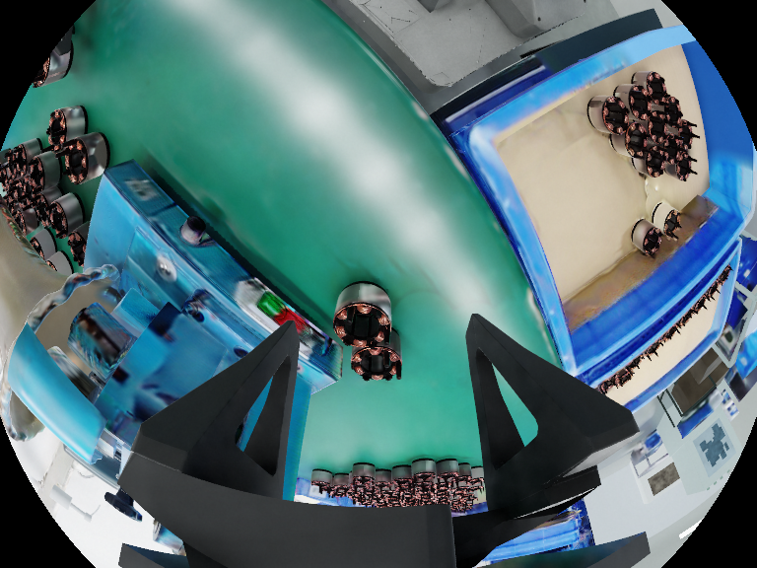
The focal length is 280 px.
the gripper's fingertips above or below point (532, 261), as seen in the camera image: below
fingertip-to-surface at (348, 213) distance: 12.1 centimeters
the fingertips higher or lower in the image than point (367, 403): higher
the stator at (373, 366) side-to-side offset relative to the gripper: left by 0.7 centimeters
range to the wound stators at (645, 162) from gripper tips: 41.4 centimeters
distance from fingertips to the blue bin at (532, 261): 17.7 centimeters
